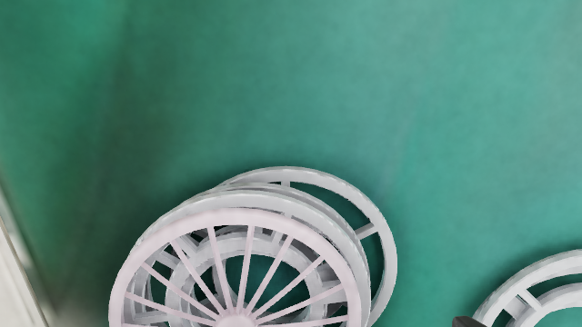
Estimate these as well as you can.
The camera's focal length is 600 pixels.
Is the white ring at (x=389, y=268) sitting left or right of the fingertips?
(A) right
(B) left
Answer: A
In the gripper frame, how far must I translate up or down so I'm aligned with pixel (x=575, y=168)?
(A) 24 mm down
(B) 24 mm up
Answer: B
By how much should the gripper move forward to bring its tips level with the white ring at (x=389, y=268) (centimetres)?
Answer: 2.6 cm
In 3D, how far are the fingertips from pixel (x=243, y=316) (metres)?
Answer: 0.009 m
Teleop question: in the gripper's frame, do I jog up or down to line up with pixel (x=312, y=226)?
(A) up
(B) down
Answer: A
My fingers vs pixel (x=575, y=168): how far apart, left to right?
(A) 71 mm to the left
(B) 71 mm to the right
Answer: B
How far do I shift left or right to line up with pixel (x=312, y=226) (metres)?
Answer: 0.011 m to the right
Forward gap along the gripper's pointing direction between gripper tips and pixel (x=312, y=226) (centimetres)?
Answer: 1.7 cm
